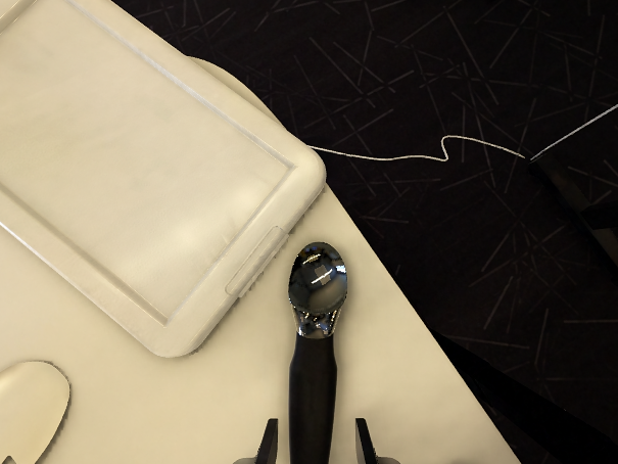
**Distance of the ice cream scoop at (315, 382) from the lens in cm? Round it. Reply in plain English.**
In camera coordinates, the ice cream scoop at (315, 382) has a depth of 16 cm.

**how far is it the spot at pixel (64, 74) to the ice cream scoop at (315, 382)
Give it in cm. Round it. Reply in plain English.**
The direct distance between the spot at pixel (64, 74) and the ice cream scoop at (315, 382) works out to 33 cm.

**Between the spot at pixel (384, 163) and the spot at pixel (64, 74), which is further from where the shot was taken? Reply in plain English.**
In this photo, of the spot at pixel (64, 74) and the spot at pixel (384, 163), the more distant one is the spot at pixel (384, 163).

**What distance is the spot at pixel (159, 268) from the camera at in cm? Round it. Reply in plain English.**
From the viewpoint of this photo, the spot at pixel (159, 268) is 19 cm away.

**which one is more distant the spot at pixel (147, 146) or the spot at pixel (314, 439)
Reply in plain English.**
Of the spot at pixel (147, 146) and the spot at pixel (314, 439), the camera is farther from the spot at pixel (147, 146).

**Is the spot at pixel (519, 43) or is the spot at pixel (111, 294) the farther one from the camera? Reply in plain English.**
Ranking the spot at pixel (519, 43) and the spot at pixel (111, 294) by depth, the farther comes out as the spot at pixel (519, 43).

